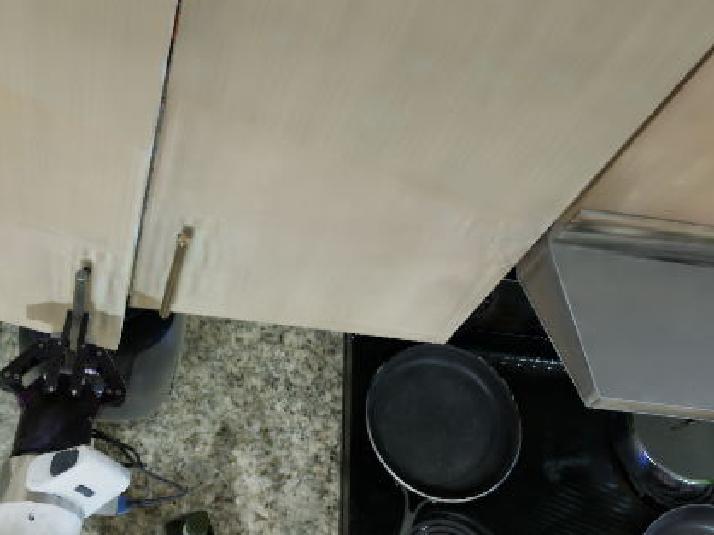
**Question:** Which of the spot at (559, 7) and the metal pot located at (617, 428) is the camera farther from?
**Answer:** the metal pot located at (617, 428)

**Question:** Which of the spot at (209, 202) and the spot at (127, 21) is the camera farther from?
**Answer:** the spot at (209, 202)

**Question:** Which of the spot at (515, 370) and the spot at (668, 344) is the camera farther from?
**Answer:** the spot at (515, 370)

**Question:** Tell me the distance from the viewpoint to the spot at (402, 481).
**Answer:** 1.85 m

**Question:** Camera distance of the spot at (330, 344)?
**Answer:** 2.04 m

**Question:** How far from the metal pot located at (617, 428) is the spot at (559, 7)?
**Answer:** 1.31 m

